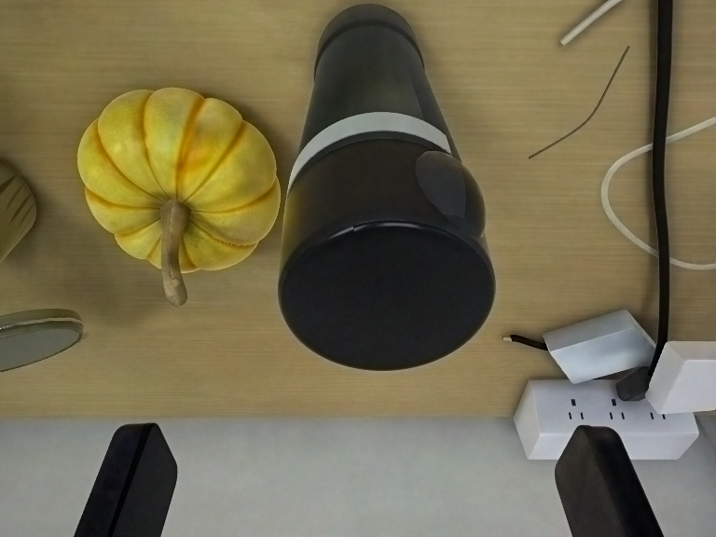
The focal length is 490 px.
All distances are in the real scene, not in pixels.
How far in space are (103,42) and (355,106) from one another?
225mm

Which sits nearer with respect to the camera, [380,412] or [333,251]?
[333,251]

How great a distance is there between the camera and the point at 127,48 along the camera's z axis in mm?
311

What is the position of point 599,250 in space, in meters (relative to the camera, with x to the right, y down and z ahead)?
(0.210, -0.016, 0.424)

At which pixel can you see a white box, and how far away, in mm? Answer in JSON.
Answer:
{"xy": [576, 351], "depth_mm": 475}

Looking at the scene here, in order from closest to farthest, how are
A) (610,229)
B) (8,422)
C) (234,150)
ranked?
(234,150)
(610,229)
(8,422)

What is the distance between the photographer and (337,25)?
274mm

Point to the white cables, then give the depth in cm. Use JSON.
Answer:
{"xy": [597, 13], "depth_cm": 29.6}

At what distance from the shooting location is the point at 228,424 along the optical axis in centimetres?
62.3

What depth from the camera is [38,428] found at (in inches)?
24.33

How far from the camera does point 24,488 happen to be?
56.0 centimetres

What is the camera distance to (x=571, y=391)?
0.530 metres

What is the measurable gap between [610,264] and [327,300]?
37.5 cm

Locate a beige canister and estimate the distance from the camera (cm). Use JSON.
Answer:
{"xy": [26, 341], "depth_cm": 33.3}

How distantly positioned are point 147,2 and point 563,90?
0.894 ft

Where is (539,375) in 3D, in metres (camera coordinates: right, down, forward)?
(0.201, 0.118, 0.540)

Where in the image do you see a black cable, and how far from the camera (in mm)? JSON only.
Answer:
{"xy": [664, 29], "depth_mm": 297}

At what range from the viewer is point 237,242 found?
0.333m

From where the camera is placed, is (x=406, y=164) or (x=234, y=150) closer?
(x=406, y=164)

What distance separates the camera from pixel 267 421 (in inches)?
24.65

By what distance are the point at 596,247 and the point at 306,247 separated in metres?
0.365
